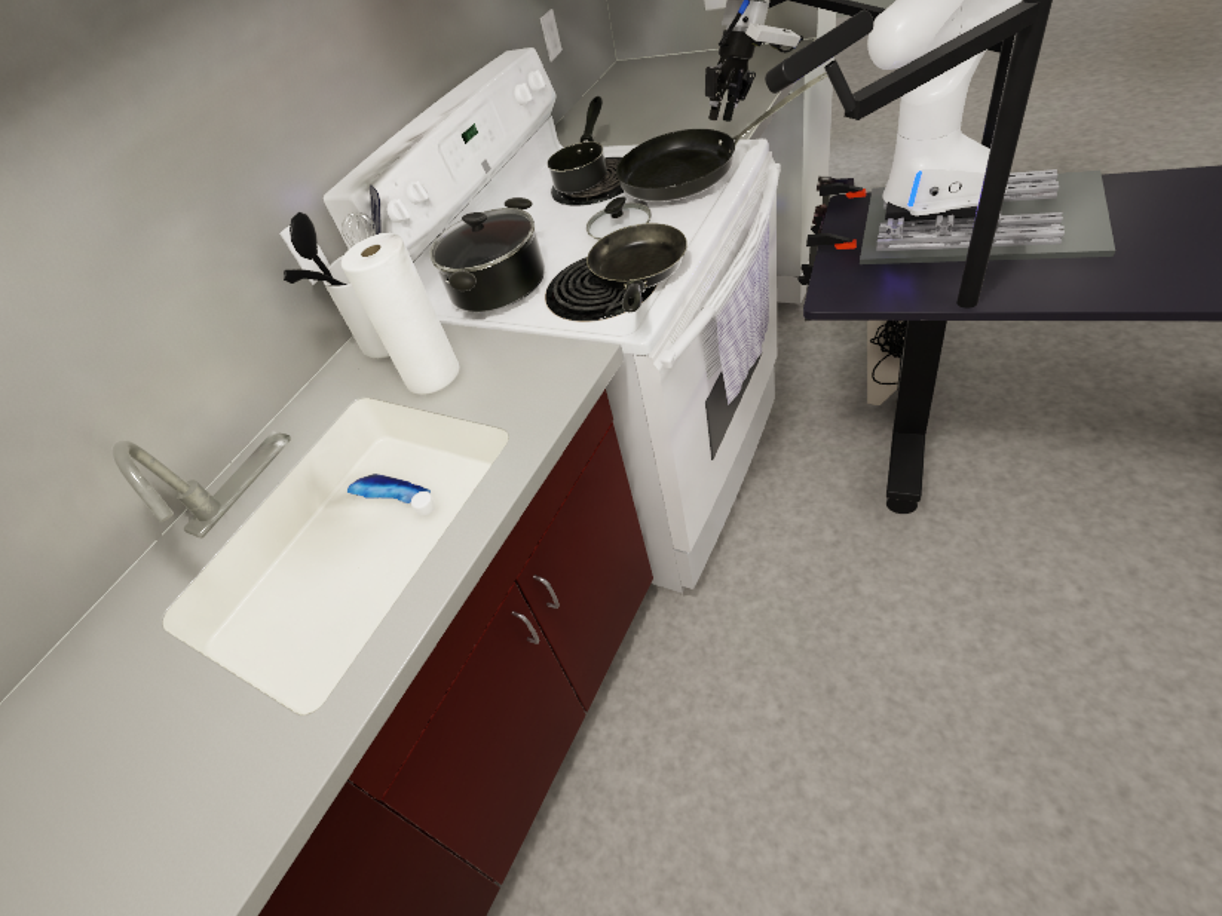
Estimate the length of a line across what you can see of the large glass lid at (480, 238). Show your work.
True span ≈ 22.7 cm
Opposite edges: (429, 255), (533, 221)
Apparent span = √((533 − 429)² + (255 − 221)²) = 109 px
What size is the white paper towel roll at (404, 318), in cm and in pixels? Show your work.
True span ≈ 30.0 cm
Opposite edges: (364, 239), (440, 390)
Apparent span = √((440 − 364)² + (390 − 239)²) = 169 px
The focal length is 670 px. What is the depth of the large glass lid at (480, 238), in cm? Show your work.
Depth = focal length × true span ÷ apparent span = 670 × 22.7 ÷ 109 = 139.5 cm
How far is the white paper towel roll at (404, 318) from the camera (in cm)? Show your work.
Depth = focal length × true span ÷ apparent span = 670 × 30.0 ÷ 169 = 118.9 cm
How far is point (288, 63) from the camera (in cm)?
124.8
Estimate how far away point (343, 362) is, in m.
1.45
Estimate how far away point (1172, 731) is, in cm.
135.7
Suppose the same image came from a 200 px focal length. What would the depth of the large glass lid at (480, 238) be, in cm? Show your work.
Depth = focal length × true span ÷ apparent span = 200 × 22.7 ÷ 109 = 41.7 cm
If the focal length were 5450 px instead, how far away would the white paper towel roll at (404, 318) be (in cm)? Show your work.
Depth = focal length × true span ÷ apparent span = 5450 × 30.0 ÷ 169 = 967.5 cm
